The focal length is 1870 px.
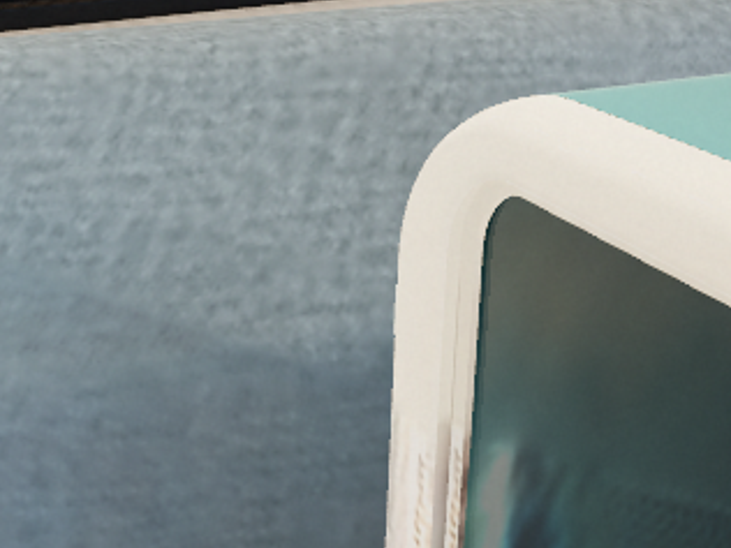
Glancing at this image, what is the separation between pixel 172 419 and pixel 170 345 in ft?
0.057

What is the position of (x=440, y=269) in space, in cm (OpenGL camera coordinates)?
(1.3, 0.1, -33.7)

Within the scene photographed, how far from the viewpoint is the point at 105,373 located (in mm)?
431

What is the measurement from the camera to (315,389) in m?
0.453

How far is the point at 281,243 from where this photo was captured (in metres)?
0.465

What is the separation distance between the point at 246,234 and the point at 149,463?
0.064 metres

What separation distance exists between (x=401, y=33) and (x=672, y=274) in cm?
24.7

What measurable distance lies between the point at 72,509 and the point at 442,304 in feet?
0.437

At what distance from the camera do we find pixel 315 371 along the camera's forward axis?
0.453 m

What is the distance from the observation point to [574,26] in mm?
542

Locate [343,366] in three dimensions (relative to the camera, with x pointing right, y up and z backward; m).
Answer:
(-0.005, -0.022, -0.456)

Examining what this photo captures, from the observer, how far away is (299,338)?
451mm

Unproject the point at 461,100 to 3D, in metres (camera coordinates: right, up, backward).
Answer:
(0.025, 0.046, -0.511)

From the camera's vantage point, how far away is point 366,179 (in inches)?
19.10

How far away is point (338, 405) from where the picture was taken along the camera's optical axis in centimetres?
45.6

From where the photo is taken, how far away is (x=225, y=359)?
17.46 inches
